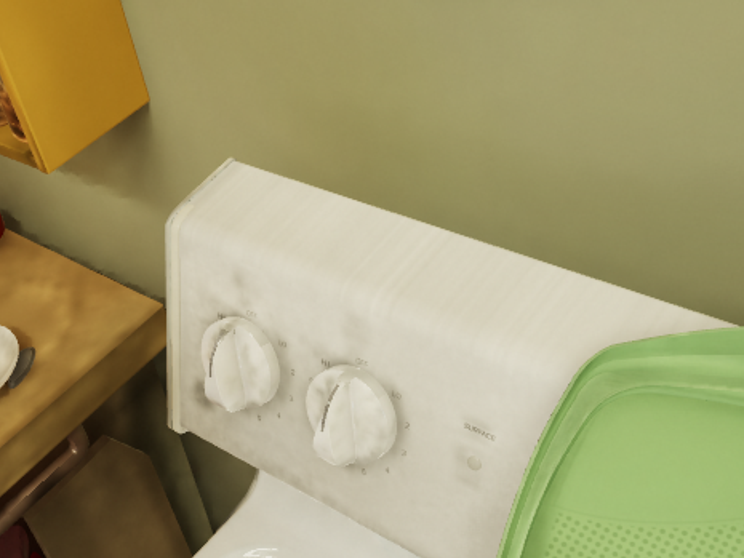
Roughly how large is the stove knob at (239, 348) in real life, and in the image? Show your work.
True span ~ 5.1 cm
Edge pixels: (236, 316), (245, 409)
Apparent span = sqrt((245 - 236)**2 + (409 - 316)**2) = 93 px
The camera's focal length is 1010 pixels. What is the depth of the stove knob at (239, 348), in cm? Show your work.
Distance = focal length * true span / apparent span = 1010 * 5.1 / 93 = 55.4 cm
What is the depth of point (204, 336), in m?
0.548
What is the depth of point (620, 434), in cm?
38.6
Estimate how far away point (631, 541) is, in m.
0.369
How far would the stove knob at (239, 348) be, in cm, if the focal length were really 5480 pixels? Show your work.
Distance = focal length * true span / apparent span = 5480 * 5.1 / 93 = 300.5 cm
